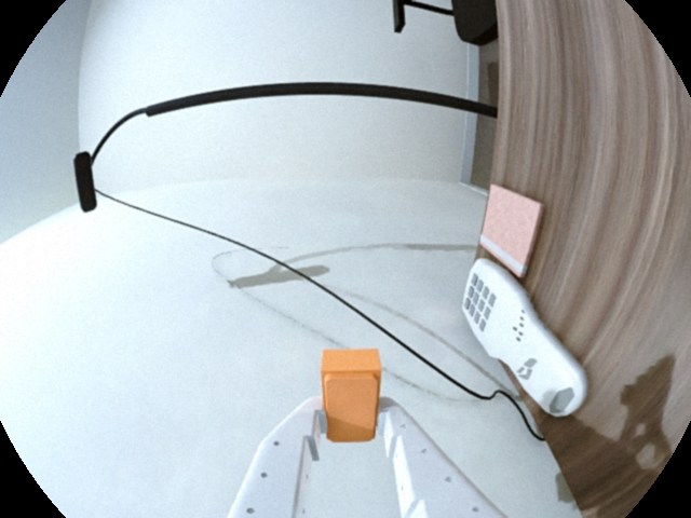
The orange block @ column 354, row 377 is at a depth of 6 cm.
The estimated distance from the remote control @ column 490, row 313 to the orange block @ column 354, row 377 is 24 cm.
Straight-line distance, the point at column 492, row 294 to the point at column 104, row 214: 144 cm.
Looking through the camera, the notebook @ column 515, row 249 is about 22 cm away.
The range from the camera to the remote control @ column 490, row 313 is 24 cm.
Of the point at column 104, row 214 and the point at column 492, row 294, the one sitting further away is the point at column 104, row 214.
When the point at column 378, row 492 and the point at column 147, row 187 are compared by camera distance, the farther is the point at column 147, row 187.
